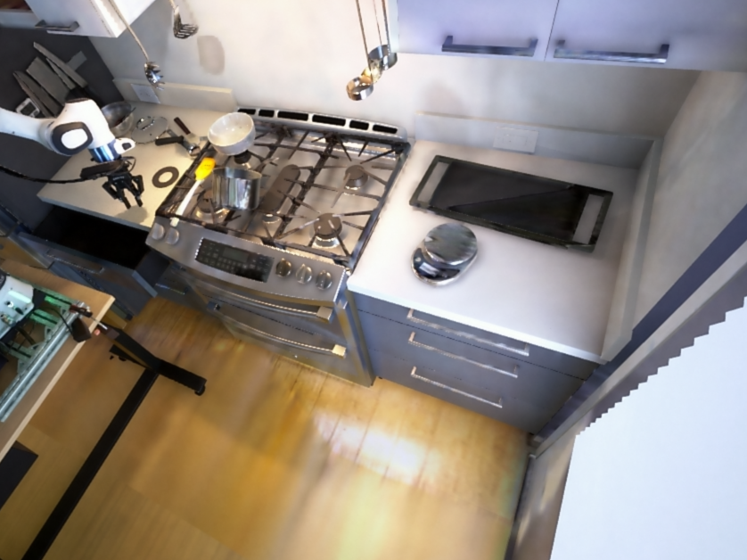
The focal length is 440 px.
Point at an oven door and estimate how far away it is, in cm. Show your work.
Position in the image: (284, 340)
Edges: (206, 306), (366, 366)
Size in the image = sqrt((366 - 206)^2 + (366 - 306)^2) = 171 px
Physical size ≈ 73.7 cm
Depth = focal length * physical size / size in the image = 440 * 73.7 / 171 = 189.6 cm
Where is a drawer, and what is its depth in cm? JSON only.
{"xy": [519, 374], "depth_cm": 134.9}
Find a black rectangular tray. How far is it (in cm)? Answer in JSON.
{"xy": [556, 219], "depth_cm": 122.0}
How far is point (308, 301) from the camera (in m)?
1.318
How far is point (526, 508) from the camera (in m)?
1.589
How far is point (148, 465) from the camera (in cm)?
207.8
